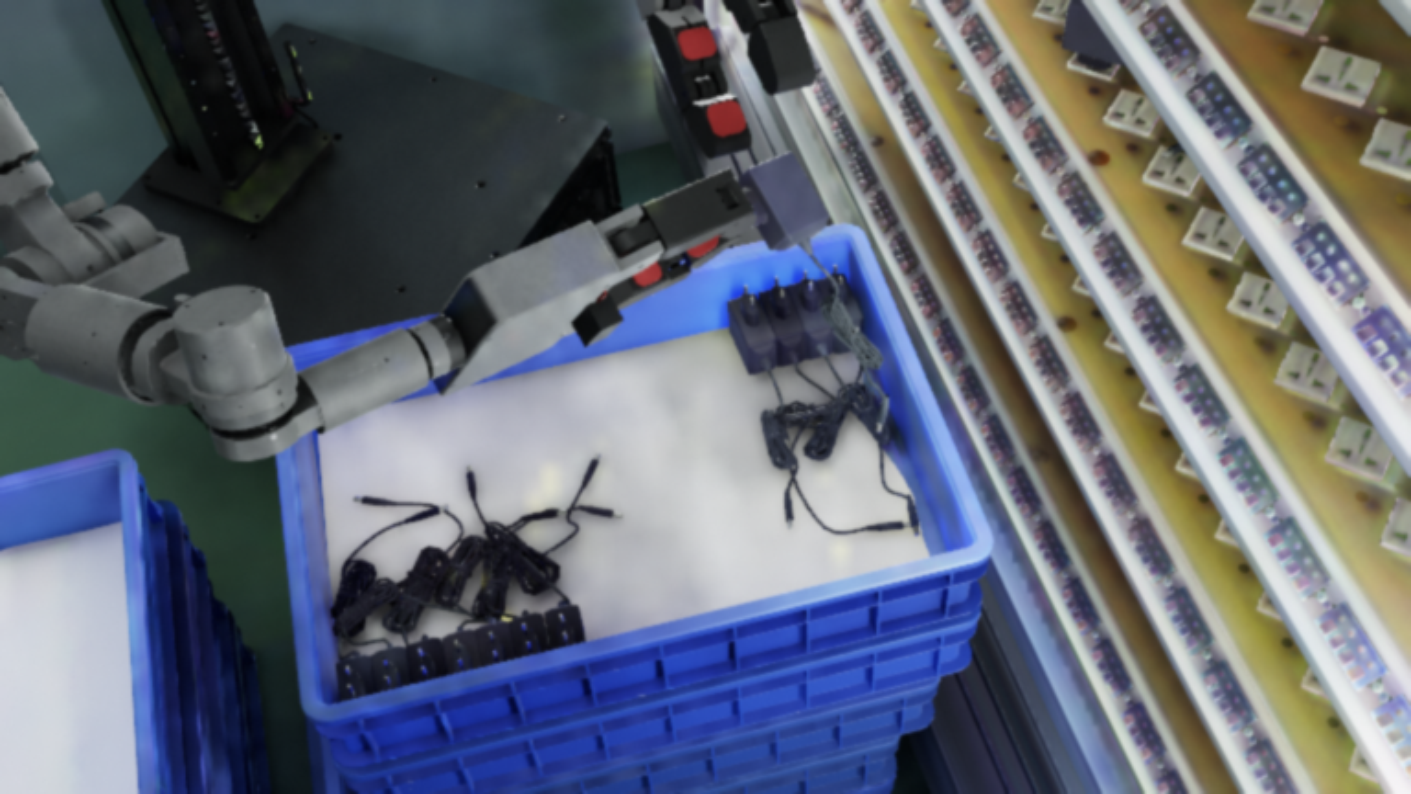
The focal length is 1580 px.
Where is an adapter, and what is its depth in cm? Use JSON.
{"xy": [776, 204], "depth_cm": 132.9}
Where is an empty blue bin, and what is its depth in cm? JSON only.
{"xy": [85, 491], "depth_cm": 171.2}
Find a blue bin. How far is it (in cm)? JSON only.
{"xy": [555, 677], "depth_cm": 141.6}
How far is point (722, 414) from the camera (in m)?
1.662
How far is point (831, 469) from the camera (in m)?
1.613
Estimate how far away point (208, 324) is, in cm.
104.6
